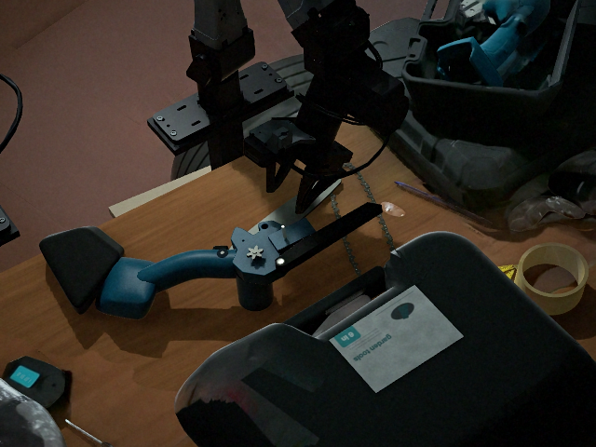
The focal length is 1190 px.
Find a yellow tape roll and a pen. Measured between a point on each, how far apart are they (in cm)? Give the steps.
Yellow tape roll: pixel (562, 259), depth ≈ 153.4 cm
Pen: pixel (451, 206), depth ≈ 161.6 cm
Gap in the image plane ≈ 14.9 cm
Depth gap = 161.6 − 153.4 = 8.2 cm
Distance = √(gap in the image plane² + depth gap²) = √(14.9² + 8.2²) = 17.0 cm
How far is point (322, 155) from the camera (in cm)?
150.4
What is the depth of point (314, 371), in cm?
128.6
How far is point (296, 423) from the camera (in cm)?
124.4
